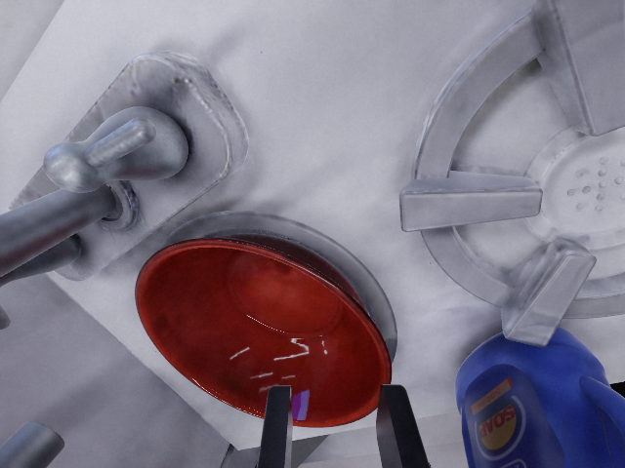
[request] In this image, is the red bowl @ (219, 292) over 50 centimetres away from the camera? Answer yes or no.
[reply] no
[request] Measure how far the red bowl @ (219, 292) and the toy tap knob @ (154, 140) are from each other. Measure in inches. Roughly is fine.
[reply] 6 inches
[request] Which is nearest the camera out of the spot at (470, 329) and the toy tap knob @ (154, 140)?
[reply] the toy tap knob @ (154, 140)
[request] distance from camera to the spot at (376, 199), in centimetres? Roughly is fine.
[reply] 15 centimetres
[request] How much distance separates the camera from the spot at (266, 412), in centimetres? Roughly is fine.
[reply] 8 centimetres
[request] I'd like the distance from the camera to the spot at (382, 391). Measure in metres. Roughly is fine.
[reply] 0.09 metres
